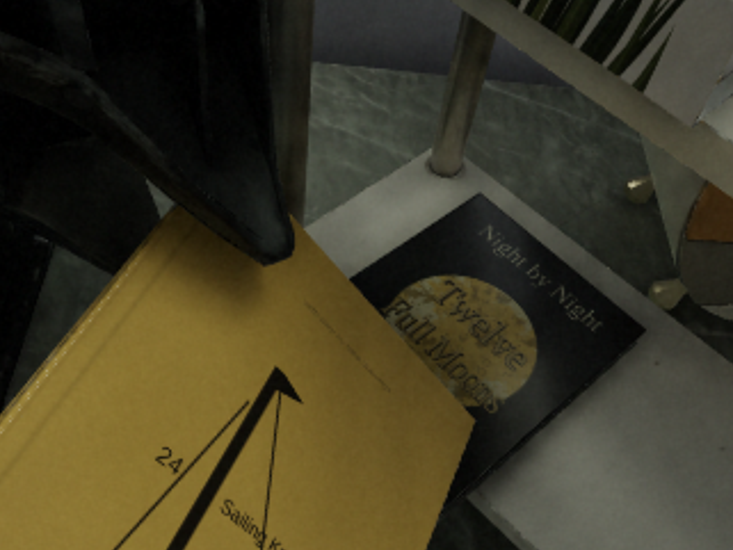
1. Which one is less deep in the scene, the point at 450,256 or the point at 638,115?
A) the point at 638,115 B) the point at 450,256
A)
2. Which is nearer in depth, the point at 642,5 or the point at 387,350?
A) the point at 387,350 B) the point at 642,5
B)
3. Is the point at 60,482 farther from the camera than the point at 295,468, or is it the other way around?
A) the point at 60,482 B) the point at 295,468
B)
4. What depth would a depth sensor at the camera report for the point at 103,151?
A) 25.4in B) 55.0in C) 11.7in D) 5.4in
C)
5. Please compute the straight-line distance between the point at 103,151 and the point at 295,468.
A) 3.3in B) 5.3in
B)
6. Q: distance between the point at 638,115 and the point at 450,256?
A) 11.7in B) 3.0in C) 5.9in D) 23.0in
A)
